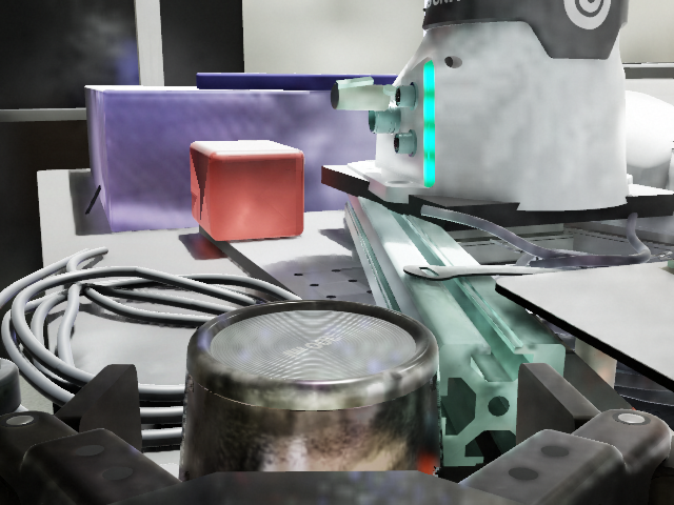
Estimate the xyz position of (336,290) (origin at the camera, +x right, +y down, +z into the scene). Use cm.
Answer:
(0.0, 2.2, 40.9)

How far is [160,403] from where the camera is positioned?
26.3 cm

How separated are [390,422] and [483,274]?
0.158 metres

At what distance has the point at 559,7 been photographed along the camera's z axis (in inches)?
15.38

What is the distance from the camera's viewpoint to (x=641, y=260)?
0.342m

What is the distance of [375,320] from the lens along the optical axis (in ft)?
0.580

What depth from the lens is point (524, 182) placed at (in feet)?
1.330

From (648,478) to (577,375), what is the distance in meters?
0.117

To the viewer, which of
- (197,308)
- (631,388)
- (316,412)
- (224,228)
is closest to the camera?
(316,412)

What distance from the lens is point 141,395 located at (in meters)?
0.260

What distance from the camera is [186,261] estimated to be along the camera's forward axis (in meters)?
0.516

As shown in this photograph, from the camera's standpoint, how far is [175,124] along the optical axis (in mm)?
608

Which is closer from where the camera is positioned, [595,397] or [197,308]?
[595,397]

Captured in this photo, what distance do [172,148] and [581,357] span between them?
460 mm

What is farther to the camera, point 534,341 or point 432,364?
point 534,341

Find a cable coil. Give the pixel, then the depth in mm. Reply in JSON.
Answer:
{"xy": [46, 384], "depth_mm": 273}

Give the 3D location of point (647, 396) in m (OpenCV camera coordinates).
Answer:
(0.115, 0.053, 0.264)

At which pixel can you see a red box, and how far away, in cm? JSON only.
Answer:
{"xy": [268, 179], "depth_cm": 53.1}

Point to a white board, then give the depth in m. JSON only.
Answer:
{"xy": [616, 314], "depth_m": 0.218}

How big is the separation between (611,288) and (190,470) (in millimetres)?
158
